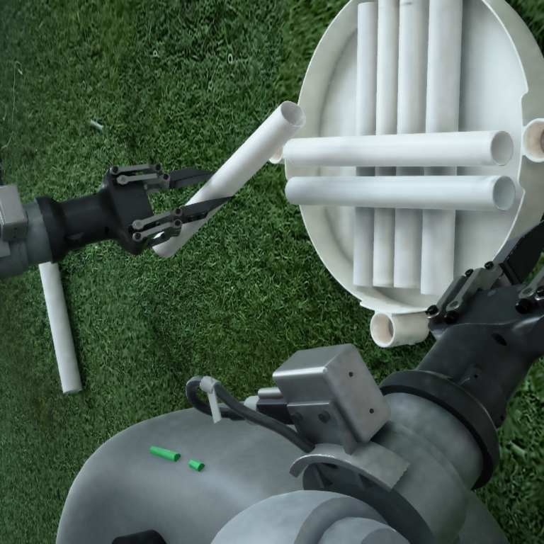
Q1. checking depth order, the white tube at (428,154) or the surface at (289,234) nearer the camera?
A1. white tube at (428,154)

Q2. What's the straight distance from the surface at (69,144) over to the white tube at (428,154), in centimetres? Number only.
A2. 81.9

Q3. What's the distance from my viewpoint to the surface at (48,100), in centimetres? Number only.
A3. 158.7

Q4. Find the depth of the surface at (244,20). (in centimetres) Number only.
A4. 117.9

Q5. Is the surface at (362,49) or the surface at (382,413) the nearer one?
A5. surface at (382,413)

